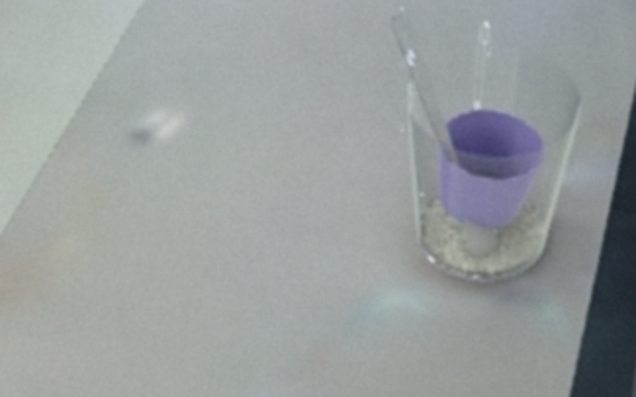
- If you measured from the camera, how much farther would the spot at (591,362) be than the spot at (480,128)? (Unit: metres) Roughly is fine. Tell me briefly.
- The spot at (591,362) is 0.93 metres farther back.
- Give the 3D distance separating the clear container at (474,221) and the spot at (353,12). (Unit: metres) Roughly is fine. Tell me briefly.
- ~0.30 metres
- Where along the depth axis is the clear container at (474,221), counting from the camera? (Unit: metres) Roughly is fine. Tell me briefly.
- It's roughly 0.90 metres from the lens.
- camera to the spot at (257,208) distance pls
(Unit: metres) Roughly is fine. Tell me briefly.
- 0.99 metres.
